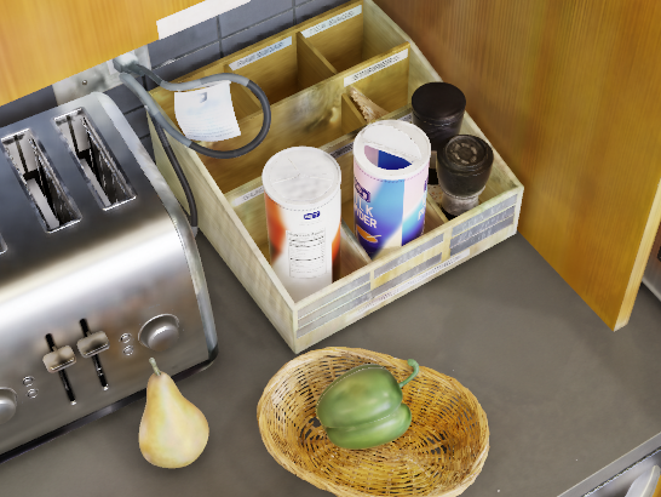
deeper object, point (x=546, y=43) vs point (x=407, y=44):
Point (x=407, y=44).
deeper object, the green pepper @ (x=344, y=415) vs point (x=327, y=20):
Point (x=327, y=20).
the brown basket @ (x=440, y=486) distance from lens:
115.3 cm.
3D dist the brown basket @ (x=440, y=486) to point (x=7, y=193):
50.1 cm.
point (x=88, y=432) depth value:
121.5 cm.
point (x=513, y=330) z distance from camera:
128.6 cm.
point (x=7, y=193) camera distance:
113.7 cm.
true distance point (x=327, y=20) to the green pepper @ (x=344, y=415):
50.2 cm.
